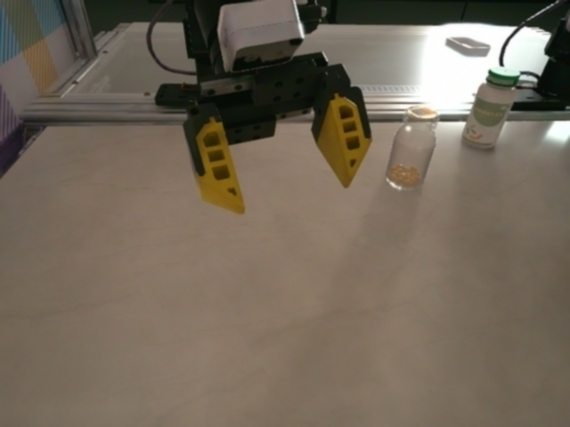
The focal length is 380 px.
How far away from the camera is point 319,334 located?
315 millimetres

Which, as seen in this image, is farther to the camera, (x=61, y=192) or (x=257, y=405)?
(x=61, y=192)

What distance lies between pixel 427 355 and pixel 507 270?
141mm

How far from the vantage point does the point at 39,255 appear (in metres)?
0.376

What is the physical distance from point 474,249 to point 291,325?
21.6 cm

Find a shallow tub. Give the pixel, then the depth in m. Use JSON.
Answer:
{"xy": [471, 45], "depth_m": 0.954}

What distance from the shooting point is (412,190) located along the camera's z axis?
47.7cm

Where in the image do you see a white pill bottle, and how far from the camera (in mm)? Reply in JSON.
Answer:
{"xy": [487, 118], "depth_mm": 535}

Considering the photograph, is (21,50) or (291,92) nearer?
(291,92)

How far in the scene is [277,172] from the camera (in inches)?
19.78

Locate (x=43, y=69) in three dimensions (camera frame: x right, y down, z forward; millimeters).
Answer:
(-442, -263, 691)

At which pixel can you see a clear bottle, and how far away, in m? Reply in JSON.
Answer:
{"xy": [413, 172], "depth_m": 0.458}

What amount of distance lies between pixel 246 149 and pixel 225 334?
0.301m

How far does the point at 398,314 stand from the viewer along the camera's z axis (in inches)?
13.11

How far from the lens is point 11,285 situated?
0.347m

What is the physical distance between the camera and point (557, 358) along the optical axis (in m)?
0.304

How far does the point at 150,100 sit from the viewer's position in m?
0.669

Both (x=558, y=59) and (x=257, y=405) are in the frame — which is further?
(x=558, y=59)

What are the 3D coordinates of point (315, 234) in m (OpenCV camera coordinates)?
(0.033, 0.023, 0.410)

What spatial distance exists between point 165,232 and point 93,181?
0.480 ft
